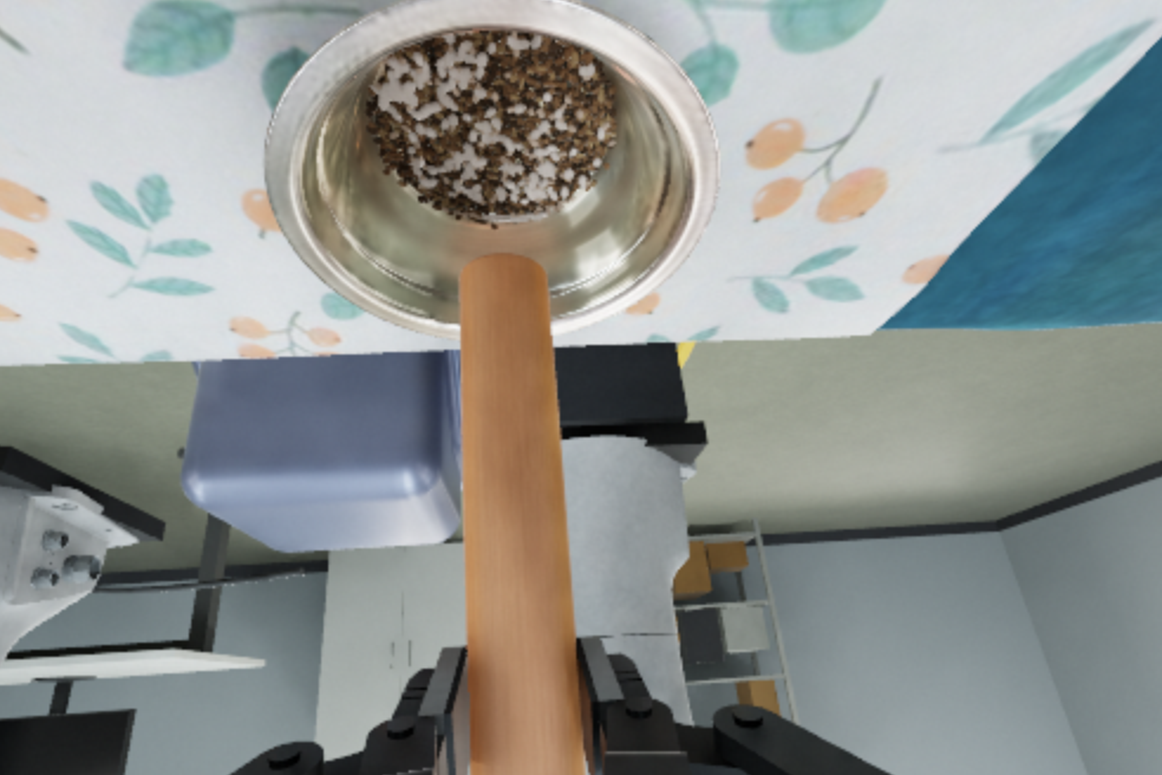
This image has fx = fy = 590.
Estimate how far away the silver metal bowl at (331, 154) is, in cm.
16.4
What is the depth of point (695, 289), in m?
0.30
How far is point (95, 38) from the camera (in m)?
0.17
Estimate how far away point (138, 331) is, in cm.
29.6
